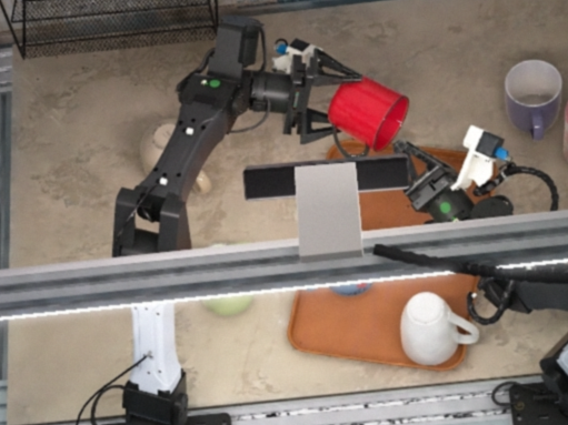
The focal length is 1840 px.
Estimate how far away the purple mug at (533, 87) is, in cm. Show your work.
Physical size ≈ 12.3 cm
Edge pixels: (533, 59), (533, 139)
Size in the image = 139 - 59 = 80 px
Distance = focal length × physical size / size in the image = 1840 × 12.3 / 80 = 282.9 cm
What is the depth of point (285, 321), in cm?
278.1
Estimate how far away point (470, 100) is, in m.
2.913
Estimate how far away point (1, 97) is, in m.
3.075
